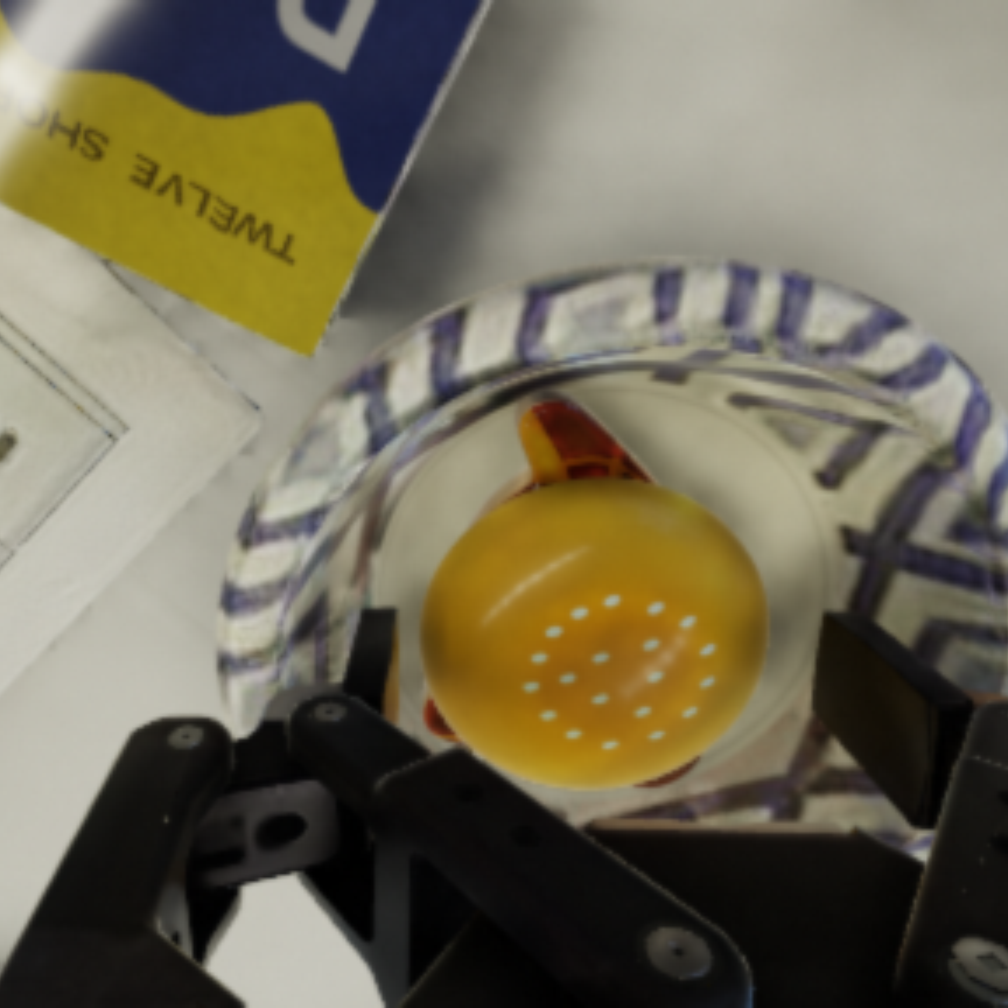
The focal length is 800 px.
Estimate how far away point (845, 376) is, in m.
0.122
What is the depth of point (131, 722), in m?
0.198
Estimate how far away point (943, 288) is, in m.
0.157
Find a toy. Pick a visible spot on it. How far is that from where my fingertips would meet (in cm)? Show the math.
Where the fingertips would meet: pixel (596, 629), depth ≈ 16.7 cm
Toy: pixel (551, 449), depth ≈ 15.4 cm
Ahead = object depth − fingertip depth = 15.4 − 16.7 = -1.3 cm
Right of the fingertips ≈ -1.1 cm
Down from the fingertips ≈ -3.7 cm
Total distance = √(ahead² + right² + down²) = √((-1.3)² + (-1.1)² + (-3.7)²) = 4.1 cm
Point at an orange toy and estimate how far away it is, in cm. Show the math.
Location: (628, 673)
Edge pixels: (420, 633), (769, 633)
Size in pixels = 769 − 420 = 349 px
Actual size ≈ 6.8 cm
Depth = focal length × actual size ÷ size in pixels = 800 × 6.8 ÷ 349 = 15.6 cm
